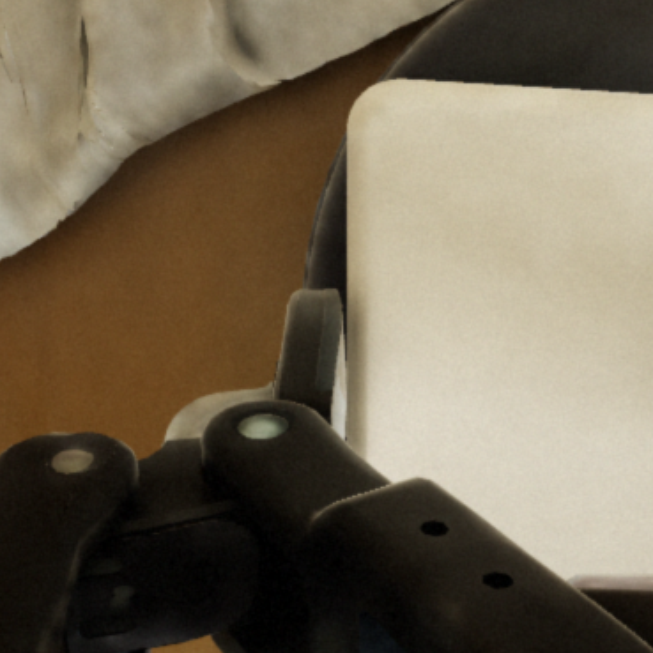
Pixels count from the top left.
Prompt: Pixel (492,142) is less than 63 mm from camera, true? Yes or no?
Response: No.

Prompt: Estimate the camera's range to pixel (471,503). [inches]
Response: Around 6.0 in.

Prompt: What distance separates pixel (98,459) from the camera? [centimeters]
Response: Around 11.0 cm.

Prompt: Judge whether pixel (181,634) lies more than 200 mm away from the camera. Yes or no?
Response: No.

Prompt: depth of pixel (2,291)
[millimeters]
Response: Around 311 mm.

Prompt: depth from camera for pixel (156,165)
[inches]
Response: Around 11.3 in.

